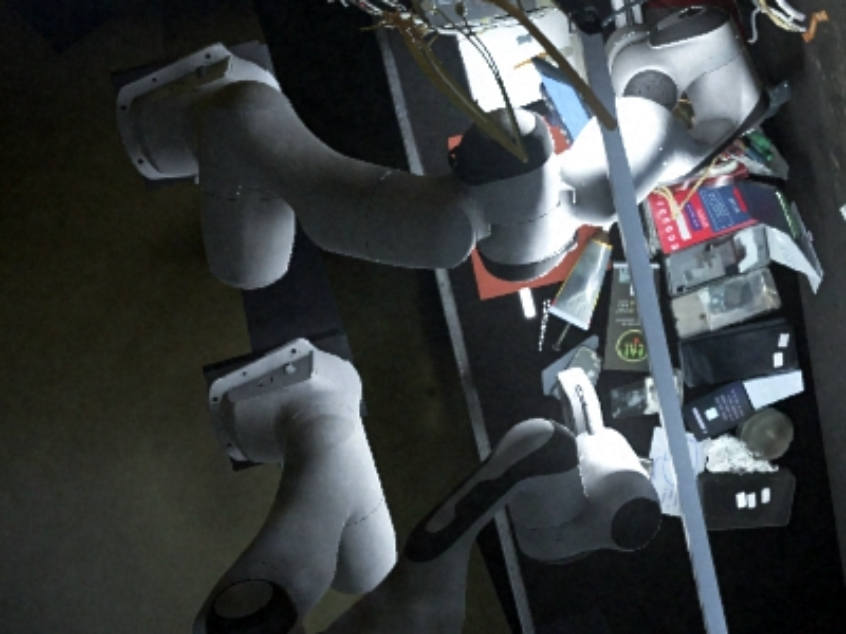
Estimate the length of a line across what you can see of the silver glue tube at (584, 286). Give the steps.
True size ≈ 14.9 cm
Edges: (567, 321), (609, 237)
Apparent size = √((609 - 567)² + (321 - 237)²) = 94 px
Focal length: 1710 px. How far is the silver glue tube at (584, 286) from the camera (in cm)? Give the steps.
Depth = focal length · true size / apparent size = 1710 · 14.9 / 94 = 271.1 cm
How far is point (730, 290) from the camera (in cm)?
266.3
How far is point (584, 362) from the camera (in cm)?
264.7
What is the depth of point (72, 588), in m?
3.407
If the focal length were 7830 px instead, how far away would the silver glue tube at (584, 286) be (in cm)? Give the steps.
Depth = focal length · true size / apparent size = 7830 · 14.9 / 94 = 1241.1 cm
